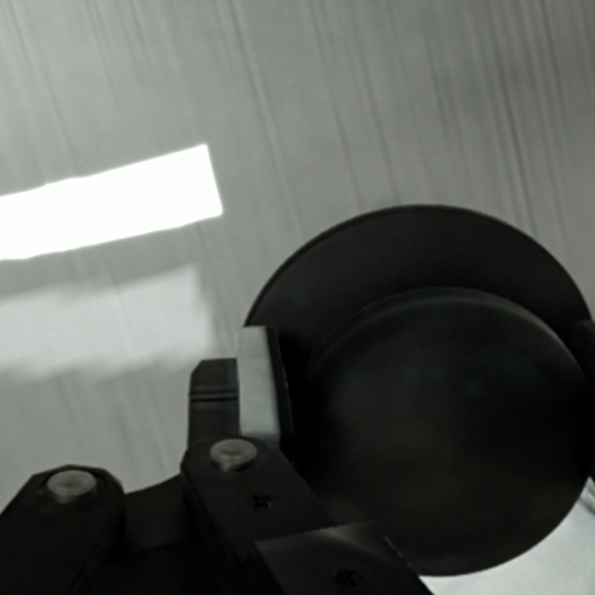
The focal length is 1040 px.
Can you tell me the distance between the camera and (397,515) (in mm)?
153

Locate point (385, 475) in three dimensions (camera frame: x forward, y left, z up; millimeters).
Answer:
(150, -12, -25)

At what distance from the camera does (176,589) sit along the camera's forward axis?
11.7 centimetres

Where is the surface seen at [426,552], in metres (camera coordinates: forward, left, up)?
(0.157, -0.018, -0.037)

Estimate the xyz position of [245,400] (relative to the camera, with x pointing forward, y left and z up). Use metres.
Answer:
(0.138, 0.007, -0.013)

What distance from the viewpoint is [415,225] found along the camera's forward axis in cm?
16.3

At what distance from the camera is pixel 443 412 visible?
0.147 m

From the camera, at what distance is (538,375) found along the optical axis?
14.9 centimetres

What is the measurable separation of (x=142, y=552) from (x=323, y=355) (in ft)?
0.155

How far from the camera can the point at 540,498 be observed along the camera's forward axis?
15.5cm

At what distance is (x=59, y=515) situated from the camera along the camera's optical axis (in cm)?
10.9

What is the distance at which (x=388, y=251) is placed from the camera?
163 mm

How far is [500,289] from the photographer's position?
0.165 meters

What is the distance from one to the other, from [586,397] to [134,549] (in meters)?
0.072
